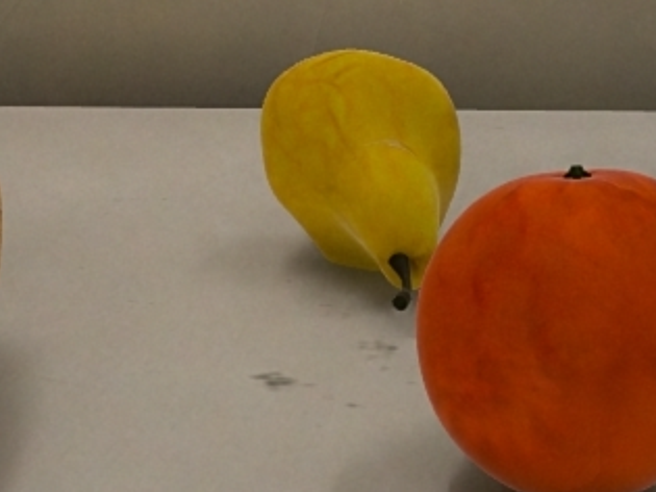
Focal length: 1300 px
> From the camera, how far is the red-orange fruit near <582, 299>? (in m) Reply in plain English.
0.236m.
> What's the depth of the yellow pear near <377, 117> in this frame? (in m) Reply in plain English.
Around 0.406m.
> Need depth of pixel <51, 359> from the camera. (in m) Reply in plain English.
It's roughly 0.368m from the lens.
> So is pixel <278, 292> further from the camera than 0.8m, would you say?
no
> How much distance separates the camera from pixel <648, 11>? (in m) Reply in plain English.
Close to 0.685m.
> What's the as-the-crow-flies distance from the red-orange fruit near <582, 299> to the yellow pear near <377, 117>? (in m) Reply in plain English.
Estimated: 0.180m.
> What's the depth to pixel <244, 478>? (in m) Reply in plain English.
0.291m or so.
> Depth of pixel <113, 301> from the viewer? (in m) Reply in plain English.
Its depth is about 0.414m.
